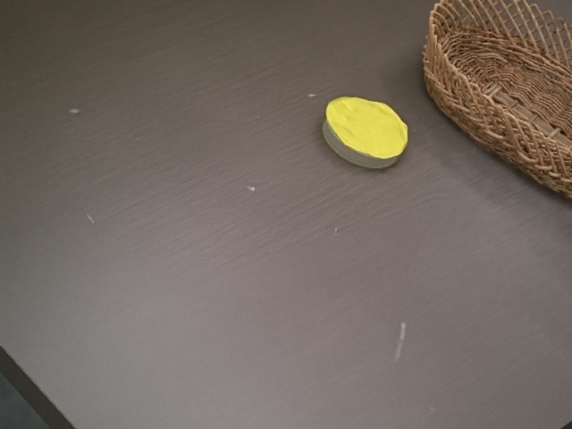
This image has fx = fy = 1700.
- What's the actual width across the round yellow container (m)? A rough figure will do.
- ~0.1 meters
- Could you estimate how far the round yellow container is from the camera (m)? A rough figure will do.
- ~1.8 meters
